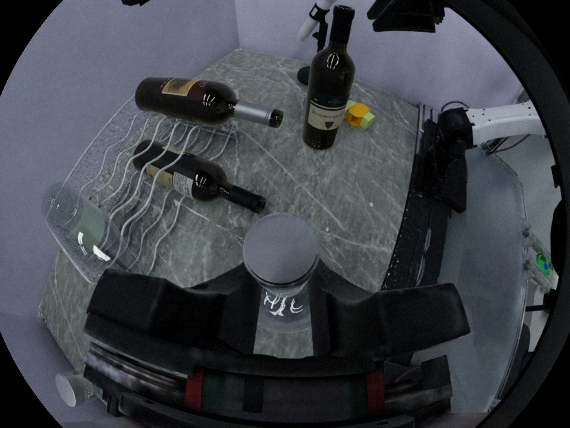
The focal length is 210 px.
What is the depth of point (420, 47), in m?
0.395
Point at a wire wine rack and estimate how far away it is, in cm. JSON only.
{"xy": [141, 211], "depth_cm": 26.4}
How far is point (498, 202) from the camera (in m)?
0.416
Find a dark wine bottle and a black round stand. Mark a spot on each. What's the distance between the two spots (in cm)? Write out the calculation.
Dark wine bottle: pixel (200, 178), depth ≈ 31.7 cm
Black round stand: pixel (322, 20), depth ≈ 37.5 cm
Difference across the image ≈ 48.8 cm
Depth difference = 37.5 - 31.7 = 5.8 cm
Distance = √(difference across the image² + depth difference²) = √(48.8² + 5.8²) = 49.1 cm
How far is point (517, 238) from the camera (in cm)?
37.7
